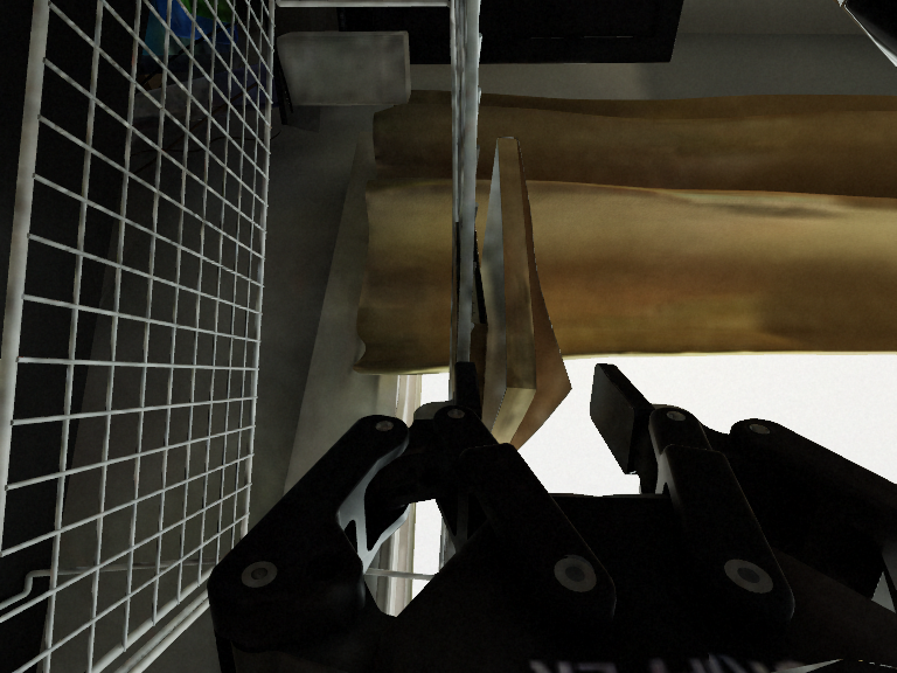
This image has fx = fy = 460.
What direction, left or right, puts the gripper in line with the white wire shelf at (30, 95)?
=> Left.
Which direction, up or down in its own view, must the hand go to point right at the book at (528, 333)?
=> Up.
how much sideways and how much vertical for the gripper to target point (534, 417)
Report lengths in inches.
=> Right by 0.4in, down by 1.2in.
Is point (145, 92) right of the gripper or left of it?
=> Left.
In the direction the fingers point, how far is the book at (528, 333) ahead of the jaws, in inches?
=> 0.4in.
Please give the horizontal and the vertical move that line up the jaws with point (98, 42). Report lengths in inches.
=> Left by 8.3in, up by 5.5in.
Does the TCP fall short of the white wire shelf at (30, 95) after 5in along its heading? (yes/no)
=> No.
